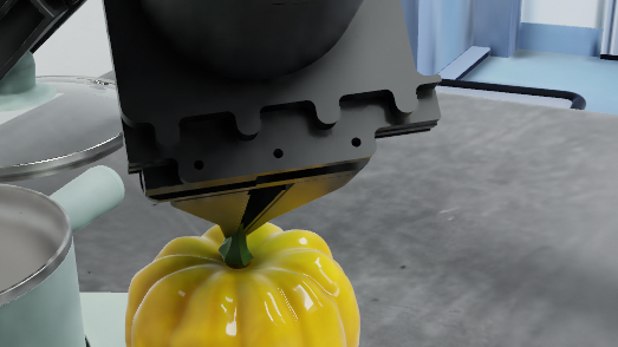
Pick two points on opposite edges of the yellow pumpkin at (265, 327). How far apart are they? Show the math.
Actual span ≈ 8.0 cm
Opposite edges: (125, 318), (359, 334)
Apparent span = √((359 − 125)² + (334 − 318)²) = 235 px
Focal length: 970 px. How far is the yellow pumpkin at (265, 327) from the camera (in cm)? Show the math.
Distance from the camera = focal length × actual span / apparent span = 970 × 8.0 / 235 = 33.0 cm
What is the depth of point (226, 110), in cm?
23.6
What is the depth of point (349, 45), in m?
0.242
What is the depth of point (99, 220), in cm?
86.1
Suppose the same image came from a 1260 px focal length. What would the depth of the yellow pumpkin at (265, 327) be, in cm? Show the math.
Distance from the camera = focal length × actual span / apparent span = 1260 × 8.0 / 235 = 42.9 cm
